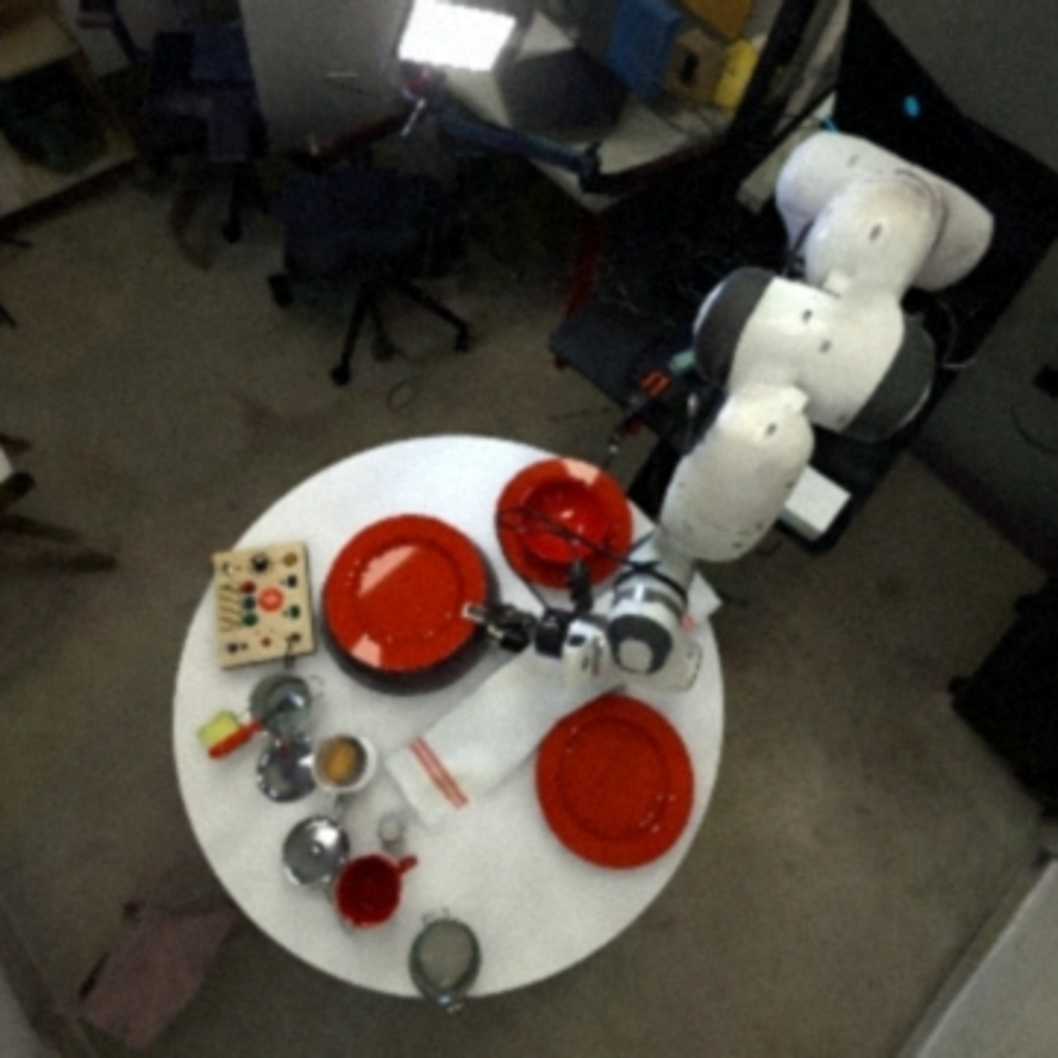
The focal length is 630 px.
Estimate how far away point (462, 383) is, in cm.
212.5
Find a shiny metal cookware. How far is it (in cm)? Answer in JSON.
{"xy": [315, 853], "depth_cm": 91.4}
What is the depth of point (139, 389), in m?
2.01
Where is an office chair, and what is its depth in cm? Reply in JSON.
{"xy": [339, 213], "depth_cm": 178.9}
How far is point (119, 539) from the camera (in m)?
1.84
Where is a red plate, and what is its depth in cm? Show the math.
Location: (427, 583)
Edge pixels: (326, 592), (484, 592)
Apparent span = 484 - 326 = 158 px
True span ≈ 25.2 cm
Depth = focal length * true span / apparent span = 630 * 25.2 / 158 = 100.5 cm
